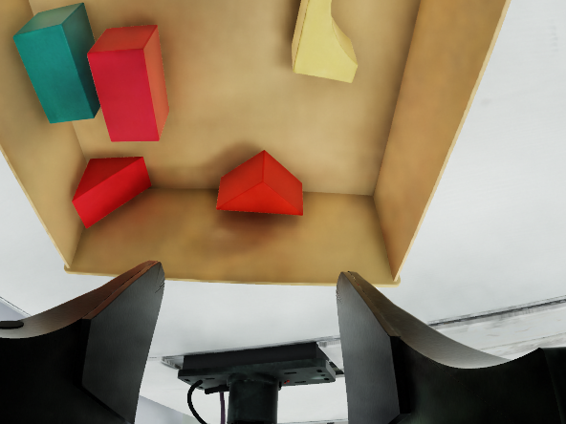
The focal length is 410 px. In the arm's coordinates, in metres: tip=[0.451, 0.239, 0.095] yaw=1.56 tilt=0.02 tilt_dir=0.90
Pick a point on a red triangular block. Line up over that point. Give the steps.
Red triangular block: at (271, 184)
Where the gripper would land: (262, 110)
Gap right in the picture ≈ 0.005 m
Gap up in the picture ≈ -0.030 m
Picture right, in the arm's axes = (cos(yaw), sin(yaw)) = (cos(1.56), sin(1.56)) = (0.011, 1.000)
Picture up, in the arm's axes = (-sin(yaw), cos(yaw)) = (-1.000, 0.011)
Move = gap right · picture right + gap up · picture up = 0.005 · (0.011, 1.000) + (-0.030) · (-1.000, 0.011) = (0.030, 0.005) m
Target = tip + move = (0.451, 0.239) + (0.030, 0.005) = (0.481, 0.244) m
Distance to move = √(0.030² + 0.005²) = 0.030 m
Lined up to begin with (within 0.02 m)? 0.030 ≥ 0.02, so no
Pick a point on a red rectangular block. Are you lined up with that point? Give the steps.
Red rectangular block: at (126, 63)
Where the gripper would land: (262, 110)
Gap right in the picture ≈ -0.054 m
Gap up in the picture ≈ 0.044 m
Picture right, in the arm's axes = (cos(yaw), sin(yaw)) = (cos(1.56), sin(1.56)) = (0.011, 1.000)
Picture up, in the arm's axes = (-sin(yaw), cos(yaw)) = (-1.000, 0.011)
Move = gap right · picture right + gap up · picture up = -0.054 · (0.011, 1.000) + 0.044 · (-1.000, 0.011) = (-0.045, -0.054) m
Target = tip + move = (0.451, 0.239) + (-0.045, -0.054) = (0.406, 0.185) m
Distance to move = √((-0.045)² + (-0.054)²) = 0.070 m
Lined up (within 0.02 m)? 0.070 ≥ 0.02, so no
